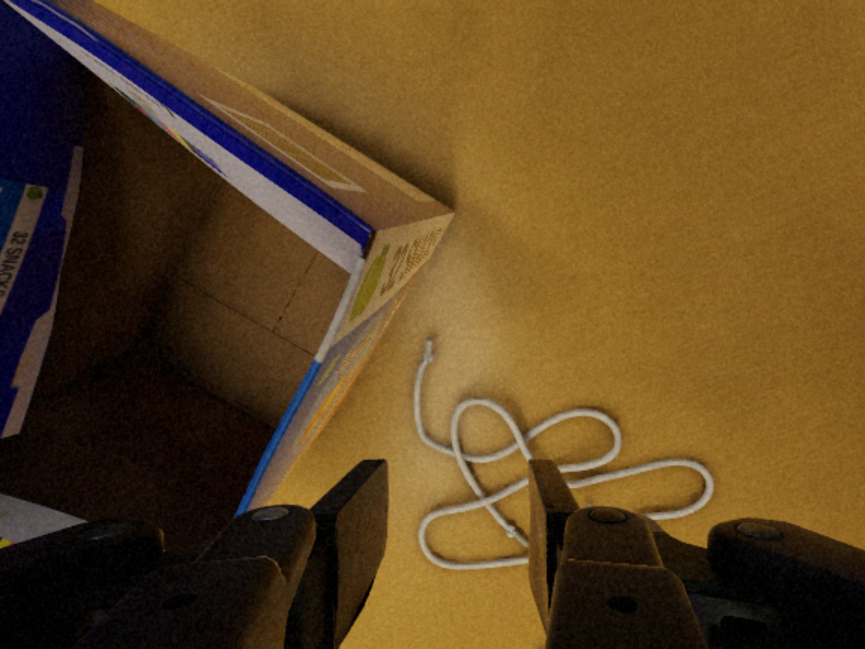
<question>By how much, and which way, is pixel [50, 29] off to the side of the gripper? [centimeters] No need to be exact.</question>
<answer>left: 12 centimeters</answer>
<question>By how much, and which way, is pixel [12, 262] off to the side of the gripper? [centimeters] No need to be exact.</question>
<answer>left: 20 centimeters</answer>
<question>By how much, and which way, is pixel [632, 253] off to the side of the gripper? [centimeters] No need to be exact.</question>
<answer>right: 12 centimeters</answer>
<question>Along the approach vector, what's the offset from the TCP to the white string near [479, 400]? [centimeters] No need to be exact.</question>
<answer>27 centimeters</answer>
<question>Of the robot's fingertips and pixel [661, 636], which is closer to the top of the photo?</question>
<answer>the robot's fingertips</answer>
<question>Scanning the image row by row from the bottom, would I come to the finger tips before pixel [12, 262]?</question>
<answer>yes</answer>
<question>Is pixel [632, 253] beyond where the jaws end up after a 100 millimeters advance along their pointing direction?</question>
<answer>yes</answer>
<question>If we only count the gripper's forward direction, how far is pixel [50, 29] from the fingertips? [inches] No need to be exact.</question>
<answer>1 inch</answer>
